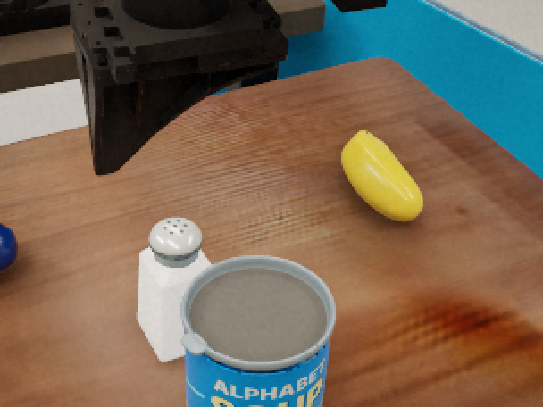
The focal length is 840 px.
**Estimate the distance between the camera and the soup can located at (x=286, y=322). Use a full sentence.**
Looking through the camera, the soup can located at (x=286, y=322) is about 36.2 centimeters away.

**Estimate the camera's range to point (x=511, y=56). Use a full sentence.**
Point (x=511, y=56) has a depth from the camera of 64.1 centimeters.

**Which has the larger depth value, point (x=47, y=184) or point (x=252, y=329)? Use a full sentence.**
Between point (x=47, y=184) and point (x=252, y=329), the greater distance from the camera belongs to point (x=47, y=184).

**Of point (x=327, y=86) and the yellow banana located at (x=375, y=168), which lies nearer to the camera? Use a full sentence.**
Between point (x=327, y=86) and the yellow banana located at (x=375, y=168), the one that comes first in depth is the yellow banana located at (x=375, y=168).

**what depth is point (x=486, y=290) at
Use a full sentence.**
Looking through the camera, point (x=486, y=290) is about 49.9 centimeters away.

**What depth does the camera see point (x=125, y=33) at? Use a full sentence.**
The range from the camera to point (x=125, y=33) is 41.2 centimeters.

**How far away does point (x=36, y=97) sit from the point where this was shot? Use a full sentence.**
The distance from the camera to point (x=36, y=97) comes out to 206.6 centimeters.

